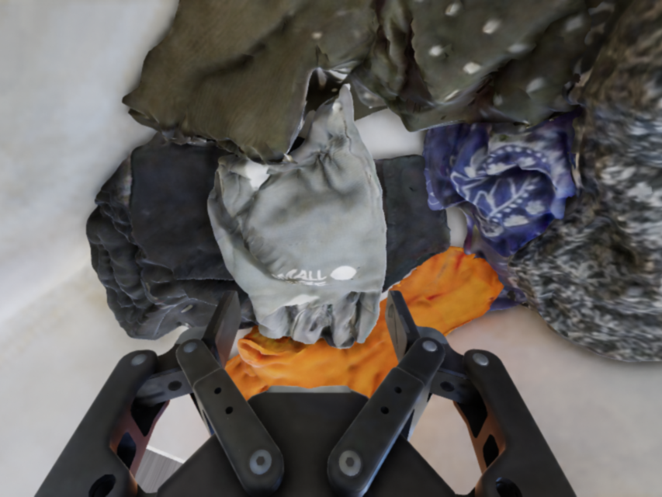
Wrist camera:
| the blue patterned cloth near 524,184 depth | 14.8 centimetres |
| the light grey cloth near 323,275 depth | 15.9 centimetres |
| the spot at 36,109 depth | 7.8 centimetres |
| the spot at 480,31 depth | 9.9 centimetres |
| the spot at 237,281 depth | 16.4 centimetres |
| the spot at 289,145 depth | 11.8 centimetres |
